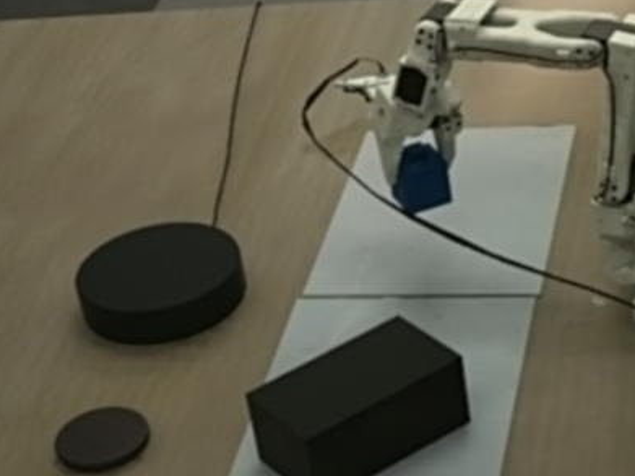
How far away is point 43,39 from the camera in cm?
222.3

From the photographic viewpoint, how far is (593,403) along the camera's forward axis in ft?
4.77

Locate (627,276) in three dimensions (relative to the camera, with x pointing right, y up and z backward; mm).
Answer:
(257, -32, -1548)

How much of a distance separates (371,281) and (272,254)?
0.12 m

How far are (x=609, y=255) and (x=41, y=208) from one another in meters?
0.61

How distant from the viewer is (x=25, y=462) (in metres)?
1.50

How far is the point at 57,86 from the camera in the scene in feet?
6.90

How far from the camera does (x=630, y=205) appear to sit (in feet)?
4.93

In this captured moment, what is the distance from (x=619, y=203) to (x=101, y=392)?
0.46 m

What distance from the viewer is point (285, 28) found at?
214.7 centimetres

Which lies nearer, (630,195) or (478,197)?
(630,195)

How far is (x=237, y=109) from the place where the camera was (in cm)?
198.7

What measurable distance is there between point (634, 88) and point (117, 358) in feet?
1.64

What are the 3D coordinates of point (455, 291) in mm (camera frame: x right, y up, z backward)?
(119, -46, -1616)

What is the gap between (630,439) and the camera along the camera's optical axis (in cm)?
140.7
